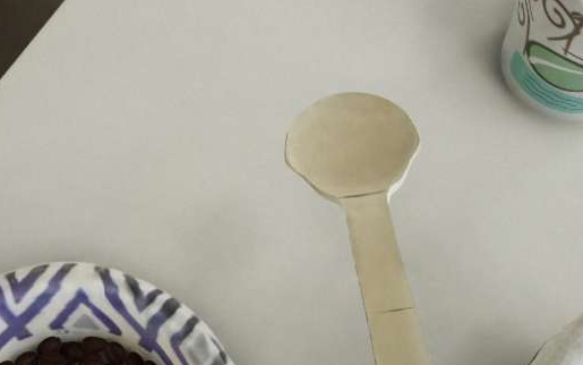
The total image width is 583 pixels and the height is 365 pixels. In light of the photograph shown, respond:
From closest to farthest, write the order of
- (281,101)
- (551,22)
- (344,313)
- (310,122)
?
(310,122), (551,22), (344,313), (281,101)

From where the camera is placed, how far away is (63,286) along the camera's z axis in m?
0.369

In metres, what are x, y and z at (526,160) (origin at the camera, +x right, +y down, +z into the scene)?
(0.109, -0.010, 0.431)

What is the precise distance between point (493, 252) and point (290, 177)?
98 millimetres

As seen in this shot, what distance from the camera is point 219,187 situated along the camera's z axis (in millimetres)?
422

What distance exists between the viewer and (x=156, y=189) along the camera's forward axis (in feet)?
1.381

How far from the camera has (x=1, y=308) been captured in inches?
14.46

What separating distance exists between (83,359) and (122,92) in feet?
0.418

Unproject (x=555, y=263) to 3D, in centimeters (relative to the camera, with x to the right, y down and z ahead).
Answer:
(11.9, 3.6, 41.7)

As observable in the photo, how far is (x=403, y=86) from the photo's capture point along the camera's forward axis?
17.33 inches

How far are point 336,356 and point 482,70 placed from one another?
154 mm

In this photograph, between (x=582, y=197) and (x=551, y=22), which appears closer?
(x=551, y=22)

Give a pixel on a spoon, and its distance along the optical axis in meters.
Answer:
[337,134], 0.266 meters

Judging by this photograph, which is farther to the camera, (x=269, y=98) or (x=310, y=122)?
(x=269, y=98)

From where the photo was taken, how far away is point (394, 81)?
0.441m

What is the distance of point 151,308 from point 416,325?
0.655ft

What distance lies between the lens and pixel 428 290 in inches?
16.19

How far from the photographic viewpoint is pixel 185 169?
1.392ft
